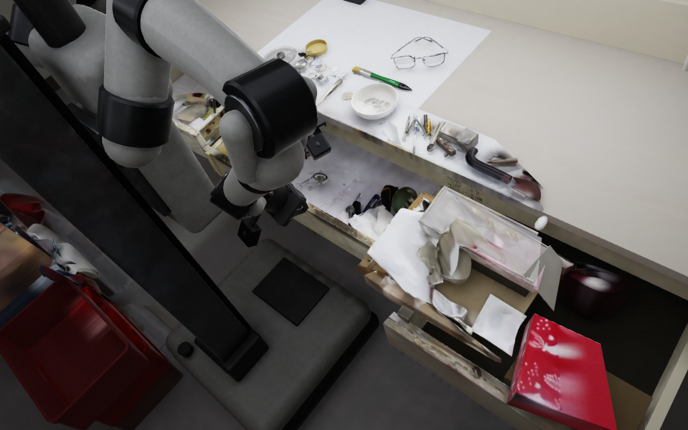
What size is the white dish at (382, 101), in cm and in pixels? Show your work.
Physical span: about 10.6 cm
Edge pixels: (350, 101), (397, 101)
Apparent span = 397 - 350 = 47 px
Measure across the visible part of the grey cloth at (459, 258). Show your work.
Physical span: about 8.5 cm
Edge pixels: (445, 231), (469, 275)
Apparent span = sqrt((469 - 445)^2 + (275 - 231)^2) = 50 px
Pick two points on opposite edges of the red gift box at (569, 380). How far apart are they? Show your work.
Physical span: about 13.5 cm
Edge pixels: (555, 421), (585, 337)
Apparent span = sqrt((585 - 555)^2 + (421 - 337)^2) = 89 px
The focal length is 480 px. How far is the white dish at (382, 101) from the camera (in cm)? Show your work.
Distance = focal length * physical span / apparent span = 480 * 10.6 / 47 = 108.3 cm
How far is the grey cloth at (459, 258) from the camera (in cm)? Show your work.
Distance = focal length * physical span / apparent span = 480 * 8.5 / 50 = 81.6 cm
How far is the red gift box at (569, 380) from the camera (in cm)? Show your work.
Distance = focal length * physical span / apparent span = 480 * 13.5 / 89 = 72.8 cm
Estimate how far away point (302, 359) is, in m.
1.344
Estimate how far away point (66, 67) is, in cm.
67.5
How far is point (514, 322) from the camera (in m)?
0.813
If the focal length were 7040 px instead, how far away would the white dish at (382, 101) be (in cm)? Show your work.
Distance = focal length * physical span / apparent span = 7040 * 10.6 / 47 = 1587.7 cm
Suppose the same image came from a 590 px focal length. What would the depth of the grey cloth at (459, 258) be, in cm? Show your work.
Distance = focal length * physical span / apparent span = 590 * 8.5 / 50 = 100.3 cm
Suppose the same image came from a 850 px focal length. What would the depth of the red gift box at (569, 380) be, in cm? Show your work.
Distance = focal length * physical span / apparent span = 850 * 13.5 / 89 = 128.9 cm
